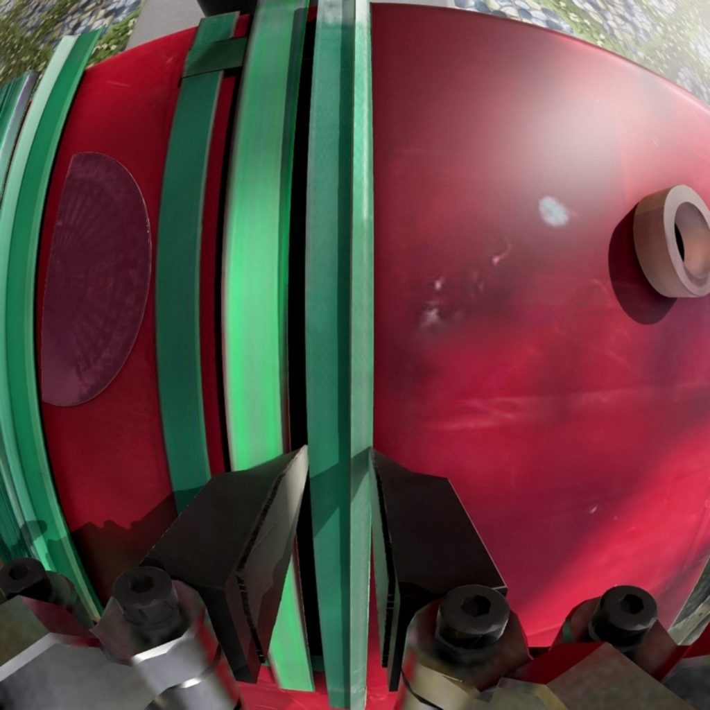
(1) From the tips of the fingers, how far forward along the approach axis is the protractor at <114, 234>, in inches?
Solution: Around 0.5in
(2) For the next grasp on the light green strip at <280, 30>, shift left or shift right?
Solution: Left
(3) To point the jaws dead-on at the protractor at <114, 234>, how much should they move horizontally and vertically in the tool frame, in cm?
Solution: 7.7cm left, 6.5cm up
